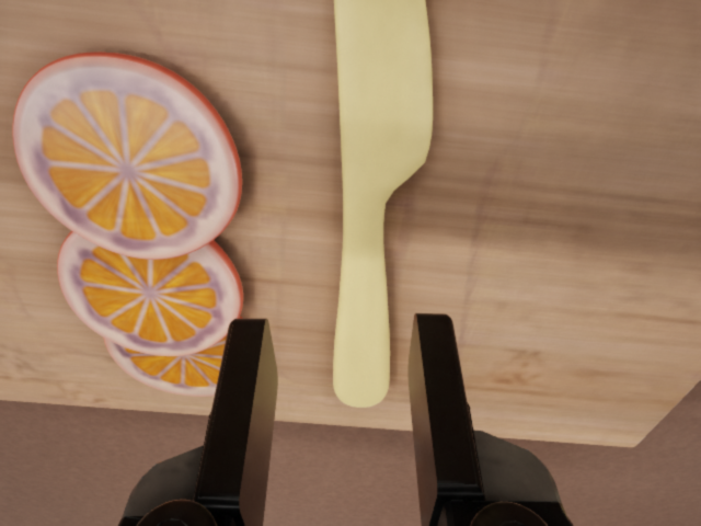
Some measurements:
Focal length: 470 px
### is the camera less than 60 millimeters away from the orange slice at (126, 119)
Write 1 for yes and 0 for no.
0

### Camera-to-yellow knife at (394, 38) range?
About 101 millimeters

### Which is nearer to us in this shot, point (696, 333) or point (678, 63)?
Point (678, 63)

### Estimate how far from the lens point (462, 64) is.
About 107 millimeters

### Find the real distance, not the image one, between point (195, 133) and point (272, 356).
About 57 millimeters

### From this vantage point, how far off is point (272, 356)?
About 101 millimeters

### Tell me the distance between the orange slice at (126, 119) and the yellow knife at (394, 38).
About 65 millimeters

### Figure out whether point (516, 247) or point (179, 84) is nearer the camera.
Point (179, 84)

